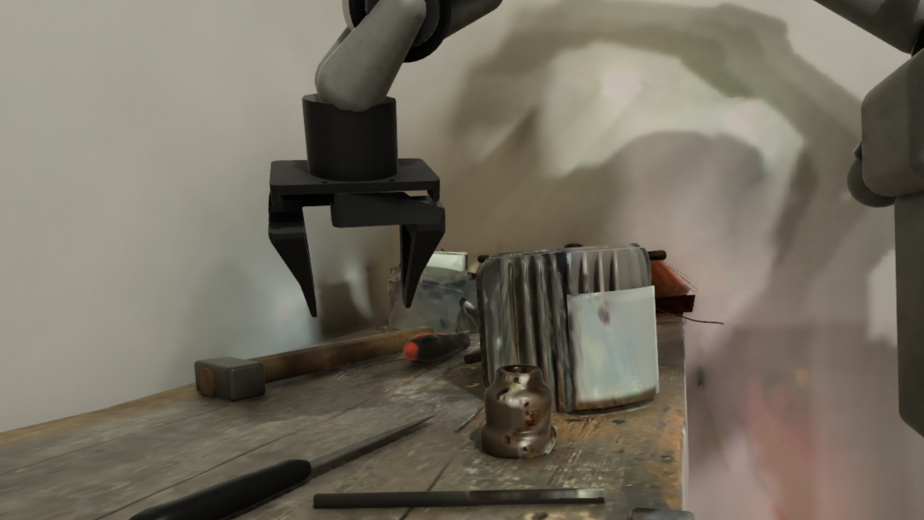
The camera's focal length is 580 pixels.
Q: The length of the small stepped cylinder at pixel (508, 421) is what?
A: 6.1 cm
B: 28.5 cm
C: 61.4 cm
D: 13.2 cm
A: A
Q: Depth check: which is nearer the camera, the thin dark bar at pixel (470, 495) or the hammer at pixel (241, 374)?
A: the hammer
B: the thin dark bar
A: B
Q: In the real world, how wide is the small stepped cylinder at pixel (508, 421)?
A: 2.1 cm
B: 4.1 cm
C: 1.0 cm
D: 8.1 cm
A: B
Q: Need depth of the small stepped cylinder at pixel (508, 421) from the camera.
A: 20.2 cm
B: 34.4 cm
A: B
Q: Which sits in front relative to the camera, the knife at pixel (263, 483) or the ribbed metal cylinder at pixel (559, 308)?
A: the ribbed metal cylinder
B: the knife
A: B
